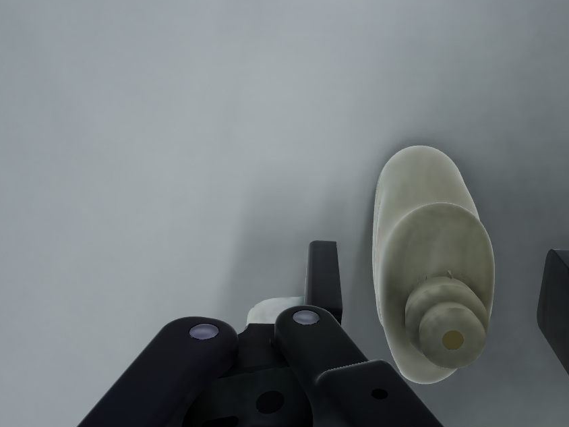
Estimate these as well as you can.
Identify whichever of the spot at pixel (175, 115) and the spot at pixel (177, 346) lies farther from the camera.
The spot at pixel (175, 115)
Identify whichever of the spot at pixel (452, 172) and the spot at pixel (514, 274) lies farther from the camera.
The spot at pixel (514, 274)
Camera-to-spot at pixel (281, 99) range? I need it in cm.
22.0 cm
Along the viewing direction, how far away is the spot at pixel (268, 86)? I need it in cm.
22.0 cm
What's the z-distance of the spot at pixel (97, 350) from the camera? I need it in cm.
24.6 cm
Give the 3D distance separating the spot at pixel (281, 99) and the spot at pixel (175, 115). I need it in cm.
3.7 cm
